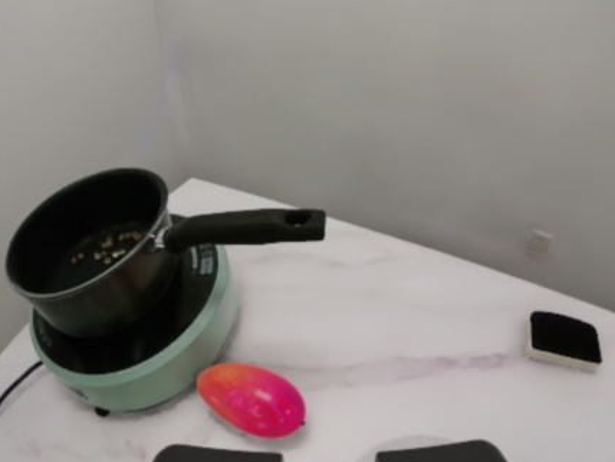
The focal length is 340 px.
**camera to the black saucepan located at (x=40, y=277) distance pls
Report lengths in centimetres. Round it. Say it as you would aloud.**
Thirty-two centimetres

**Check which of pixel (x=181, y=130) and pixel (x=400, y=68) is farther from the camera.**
Pixel (x=181, y=130)

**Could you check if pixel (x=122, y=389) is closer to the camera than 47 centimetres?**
Yes

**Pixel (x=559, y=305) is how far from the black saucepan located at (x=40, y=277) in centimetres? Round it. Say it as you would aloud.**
Sixty-nine centimetres

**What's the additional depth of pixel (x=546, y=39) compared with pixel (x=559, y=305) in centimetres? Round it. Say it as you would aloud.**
Thirty-one centimetres

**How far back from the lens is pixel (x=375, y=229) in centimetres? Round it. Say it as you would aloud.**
One hundred forty centimetres

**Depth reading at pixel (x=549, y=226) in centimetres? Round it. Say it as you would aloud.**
One hundred three centimetres

